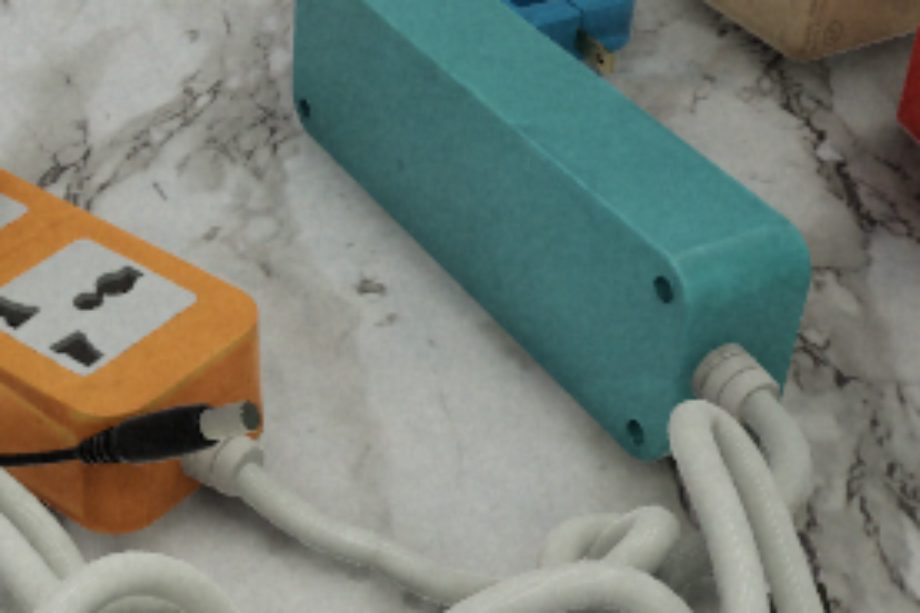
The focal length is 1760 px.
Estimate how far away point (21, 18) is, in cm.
52.2
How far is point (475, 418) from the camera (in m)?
0.375
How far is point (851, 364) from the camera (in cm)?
38.8
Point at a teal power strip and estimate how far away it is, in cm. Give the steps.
Pixel: (491, 124)
Edges: (450, 273), (626, 97)
Size in the image = √((626 - 450)² + (273 - 97)²) = 249 px
Real size ≈ 5.9 cm
Distance = focal length × real size / size in the image = 1760 × 5.9 / 249 = 41.7 cm
